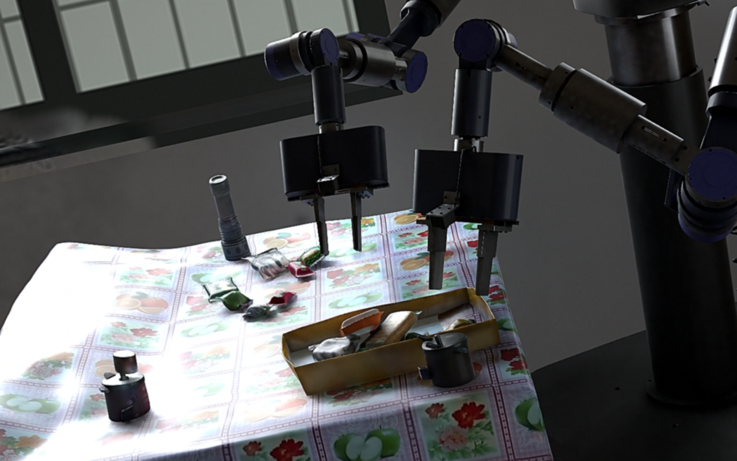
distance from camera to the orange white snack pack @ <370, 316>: 222 cm
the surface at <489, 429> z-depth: 204 cm
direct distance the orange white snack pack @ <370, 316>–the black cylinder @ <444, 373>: 19 cm
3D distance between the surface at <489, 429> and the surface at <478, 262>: 26 cm
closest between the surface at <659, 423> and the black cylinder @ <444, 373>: the black cylinder @ <444, 373>
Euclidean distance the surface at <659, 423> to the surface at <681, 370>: 10 cm
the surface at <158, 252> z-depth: 287 cm
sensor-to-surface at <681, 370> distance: 264 cm
